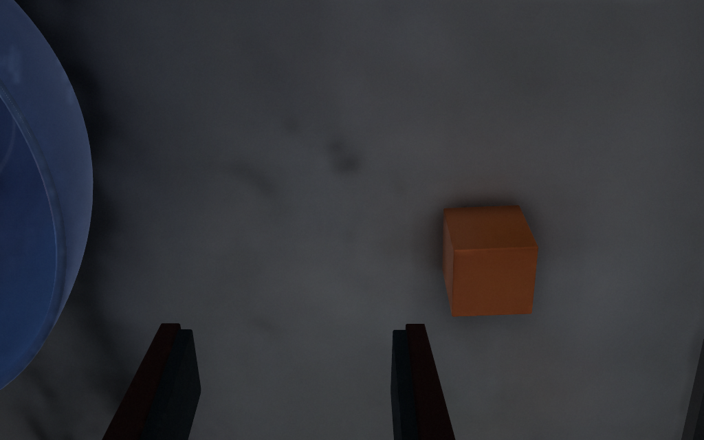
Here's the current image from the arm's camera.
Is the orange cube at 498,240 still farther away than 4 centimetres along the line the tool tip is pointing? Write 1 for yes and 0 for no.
1
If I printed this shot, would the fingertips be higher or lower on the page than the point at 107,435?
The fingertips are higher in the shot.
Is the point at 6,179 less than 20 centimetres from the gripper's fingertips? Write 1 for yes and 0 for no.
1
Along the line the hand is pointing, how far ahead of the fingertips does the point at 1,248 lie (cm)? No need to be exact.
8 centimetres.
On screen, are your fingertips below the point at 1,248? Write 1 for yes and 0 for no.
1.
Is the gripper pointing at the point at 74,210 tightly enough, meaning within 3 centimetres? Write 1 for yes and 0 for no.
0
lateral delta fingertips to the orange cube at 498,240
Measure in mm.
Something like 62 millimetres to the right.
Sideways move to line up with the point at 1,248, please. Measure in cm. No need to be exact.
Just about 11 centimetres to the left.
